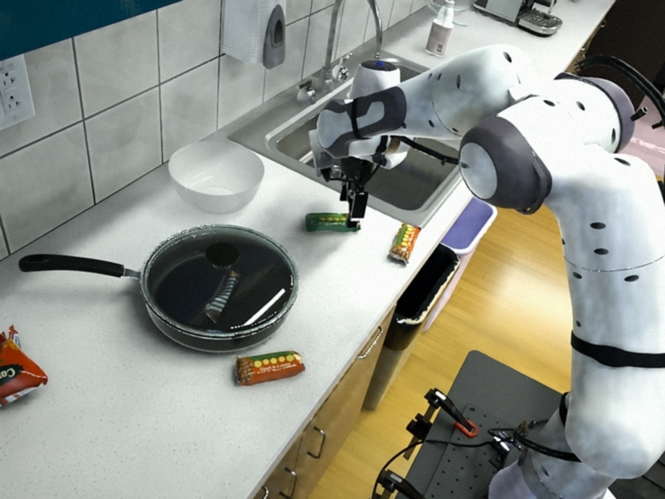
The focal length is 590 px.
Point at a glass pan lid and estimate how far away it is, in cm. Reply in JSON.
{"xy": [256, 272], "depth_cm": 104.4}
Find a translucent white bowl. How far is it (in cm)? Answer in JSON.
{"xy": [198, 173], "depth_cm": 134.1}
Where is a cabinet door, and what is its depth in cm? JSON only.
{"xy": [339, 420], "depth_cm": 149.2}
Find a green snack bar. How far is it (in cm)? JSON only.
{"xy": [329, 223], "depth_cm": 128.0}
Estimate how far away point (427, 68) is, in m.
2.007
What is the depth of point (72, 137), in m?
1.098
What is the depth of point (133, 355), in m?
0.980
